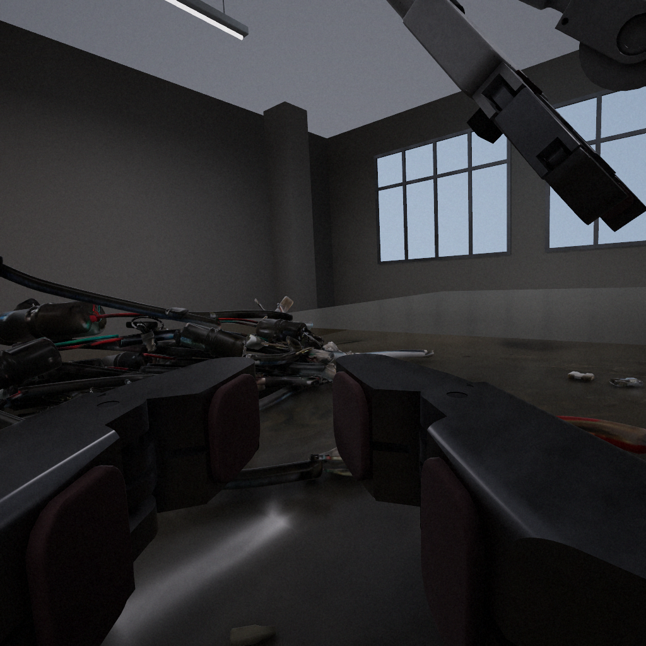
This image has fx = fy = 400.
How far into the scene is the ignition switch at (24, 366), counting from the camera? It's roughly 262 millimetres from the lens.
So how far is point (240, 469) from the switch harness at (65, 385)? Straight line: 217 millimetres.
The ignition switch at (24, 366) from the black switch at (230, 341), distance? Just about 138 millimetres.
